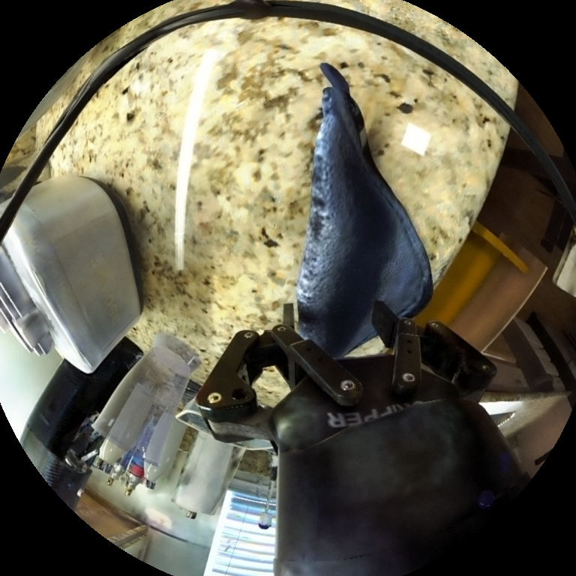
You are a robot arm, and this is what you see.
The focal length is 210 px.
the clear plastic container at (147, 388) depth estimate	8.2 inches
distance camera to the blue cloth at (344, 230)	4.8 inches
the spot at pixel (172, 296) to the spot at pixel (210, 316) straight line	2.2 inches
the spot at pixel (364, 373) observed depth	3.3 inches
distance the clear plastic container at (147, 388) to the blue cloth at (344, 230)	11.0 inches
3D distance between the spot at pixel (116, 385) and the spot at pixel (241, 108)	20.9 inches
